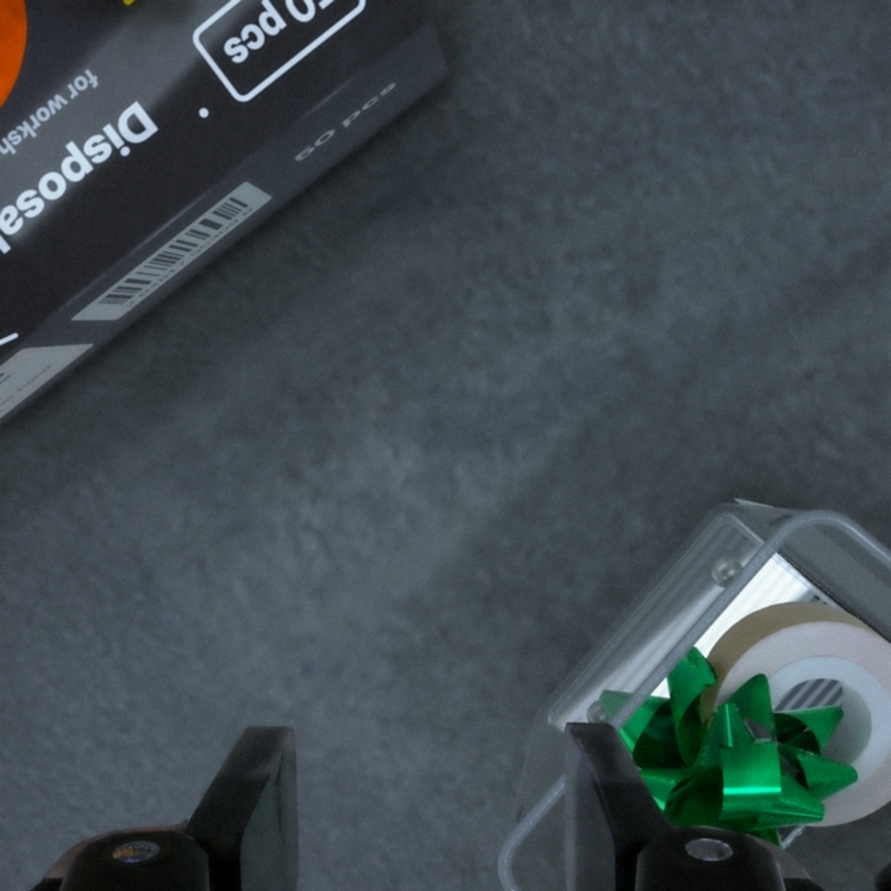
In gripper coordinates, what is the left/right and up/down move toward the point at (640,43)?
Right 0.051 metres, then up 0.146 metres.
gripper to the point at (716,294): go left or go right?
Right.
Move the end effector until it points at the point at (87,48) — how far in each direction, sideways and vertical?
Left 0.070 metres, then up 0.125 metres.
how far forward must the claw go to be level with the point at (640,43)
~0.127 metres.
